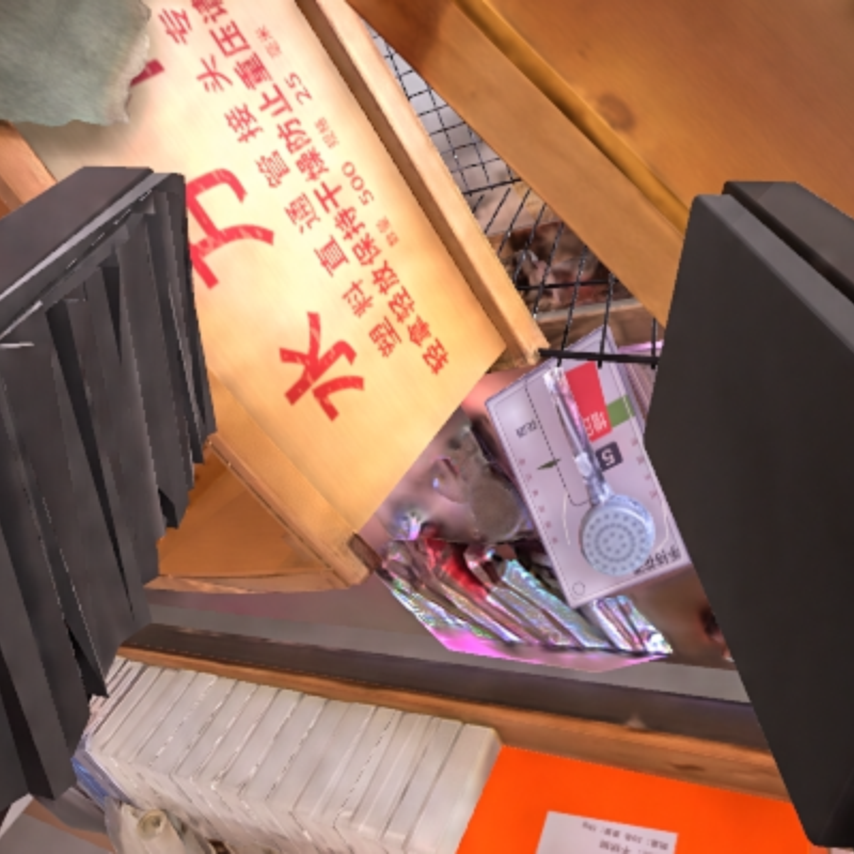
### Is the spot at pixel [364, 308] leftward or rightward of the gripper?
left

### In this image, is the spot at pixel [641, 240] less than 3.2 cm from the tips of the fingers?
no

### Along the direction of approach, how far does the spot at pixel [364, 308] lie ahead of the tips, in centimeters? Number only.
39.2

